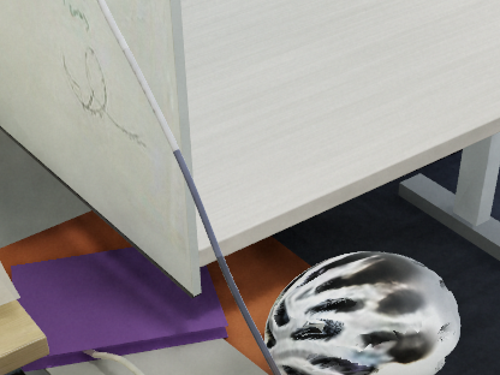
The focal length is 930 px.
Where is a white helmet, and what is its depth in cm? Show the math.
Position in the image: (404, 333)
Edges: (278, 295), (445, 356)
Span in pixels = √((445 − 278)² + (356 − 295)²) = 178 px
Real span ≈ 22.5 cm
Distance = focal length × real span / span in pixels = 930 × 22.5 / 178 = 117.6 cm
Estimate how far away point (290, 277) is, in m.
1.375
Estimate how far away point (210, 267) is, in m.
1.401
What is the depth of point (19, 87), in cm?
135.5
